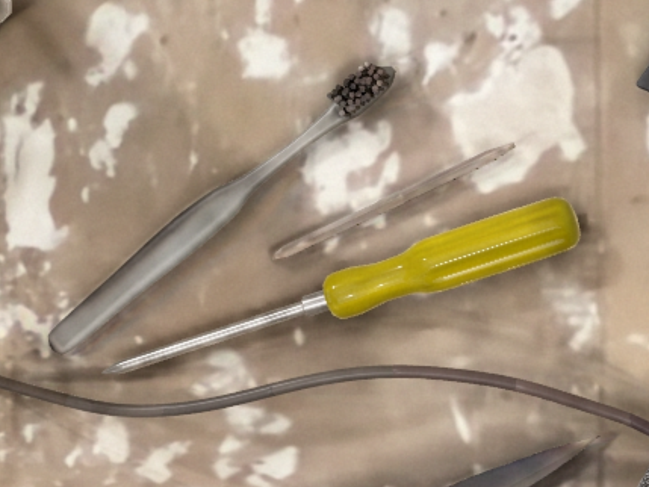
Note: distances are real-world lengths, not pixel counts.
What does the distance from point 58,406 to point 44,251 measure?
70 millimetres

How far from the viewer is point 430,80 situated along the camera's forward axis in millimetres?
1017

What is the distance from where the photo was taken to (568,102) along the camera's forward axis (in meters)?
1.002

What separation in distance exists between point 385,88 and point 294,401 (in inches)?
5.65

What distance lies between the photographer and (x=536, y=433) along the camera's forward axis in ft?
3.276

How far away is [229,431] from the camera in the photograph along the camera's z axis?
40.60 inches

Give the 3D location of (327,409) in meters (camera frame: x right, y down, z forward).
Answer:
(0.001, 0.073, 1.021)

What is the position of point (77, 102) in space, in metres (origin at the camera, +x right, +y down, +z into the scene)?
(-0.112, -0.064, 1.056)

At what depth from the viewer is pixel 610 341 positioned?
993mm

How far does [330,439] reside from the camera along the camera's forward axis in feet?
3.346

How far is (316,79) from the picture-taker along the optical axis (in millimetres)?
1029

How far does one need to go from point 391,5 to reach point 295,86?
0.182 feet

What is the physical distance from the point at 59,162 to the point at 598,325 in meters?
0.256

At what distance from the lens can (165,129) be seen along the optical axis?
1.045m
